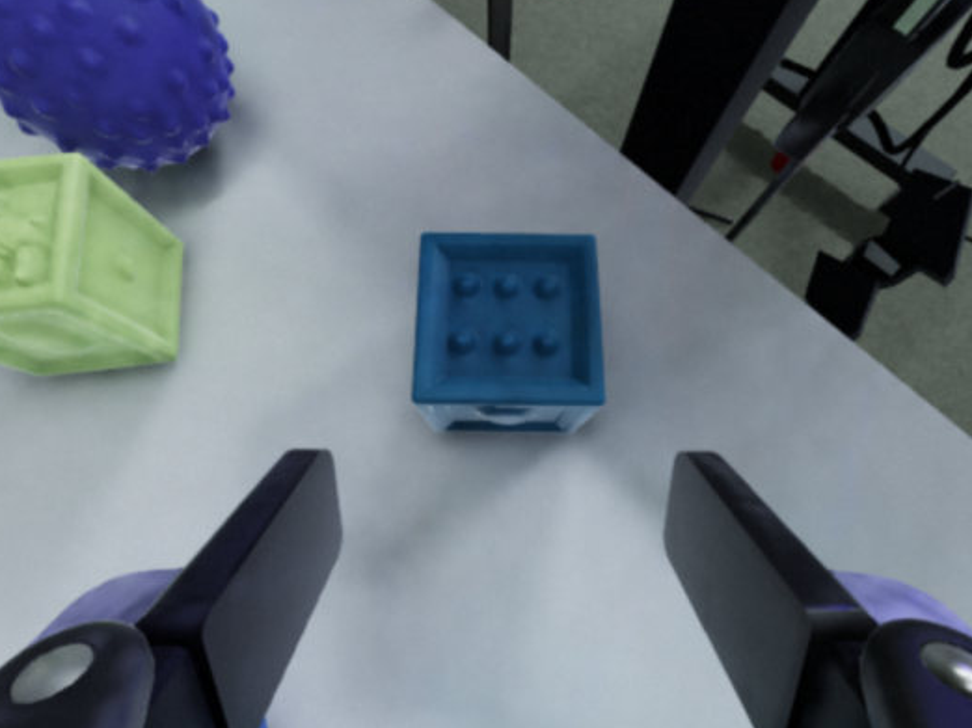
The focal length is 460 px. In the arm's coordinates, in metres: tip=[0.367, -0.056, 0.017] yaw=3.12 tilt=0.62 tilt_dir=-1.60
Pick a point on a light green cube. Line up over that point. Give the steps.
Light green cube: pixel (88, 280)
Where the gripper would land: (497, 492)
Error right in the picture ≈ -0.132 m
Error up in the picture ≈ 0.065 m
Picture right, in the arm's axes = (cos(yaw), sin(yaw)) = (cos(3.12), sin(3.12)) = (-1.000, 0.022)
Picture up, in the arm's axes = (-sin(yaw), cos(yaw)) = (-0.022, -1.000)
Move = error right × picture right + error up × picture up = -0.132 × (-1.000, 0.022) + 0.065 × (-0.022, -1.000) = (0.131, -0.068) m
New position = tip + move = (0.367, -0.056) + (0.131, -0.068) = (0.498, -0.124) m
Distance to move = √(0.131² + (-0.068)²) = 0.148 m
Lined up before the move (within 0.02 m)? 0.148 ≥ 0.02, so no
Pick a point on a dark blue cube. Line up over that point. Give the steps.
Dark blue cube: pixel (507, 308)
Where the gripper would land: (497, 492)
Error right in the picture ≈ 0.003 m
Error up in the picture ≈ 0.051 m
Picture right, in the arm's axes = (cos(yaw), sin(yaw)) = (cos(3.12), sin(3.12)) = (-1.000, 0.022)
Picture up, in the arm's axes = (-sin(yaw), cos(yaw)) = (-0.022, -1.000)
Move = error right × picture right + error up × picture up = 0.003 × (-1.000, 0.022) + 0.051 × (-0.022, -1.000) = (-0.004, -0.051) m
New position = tip + move = (0.367, -0.056) + (-0.004, -0.051) = (0.363, -0.107) m
Distance to move = √((-0.004)² + (-0.051)²) = 0.051 m
Lined up before the move (within 0.02 m)? 0.051 ≥ 0.02, so no
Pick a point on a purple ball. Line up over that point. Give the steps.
Purple ball: pixel (79, 75)
Where the gripper would land: (497, 492)
Error right in the picture ≈ -0.135 m
Error up in the picture ≈ 0.128 m
Picture right, in the arm's axes = (cos(yaw), sin(yaw)) = (cos(3.12), sin(3.12)) = (-1.000, 0.022)
Picture up, in the arm's axes = (-sin(yaw), cos(yaw)) = (-0.022, -1.000)
Move = error right × picture right + error up × picture up = -0.135 × (-1.000, 0.022) + 0.128 × (-0.022, -1.000) = (0.132, -0.131) m
New position = tip + move = (0.367, -0.056) + (0.132, -0.131) = (0.499, -0.187) m
Distance to move = √(0.132² + (-0.131)²) = 0.186 m
Lined up before the move (within 0.02 m)? 0.186 ≥ 0.02, so no
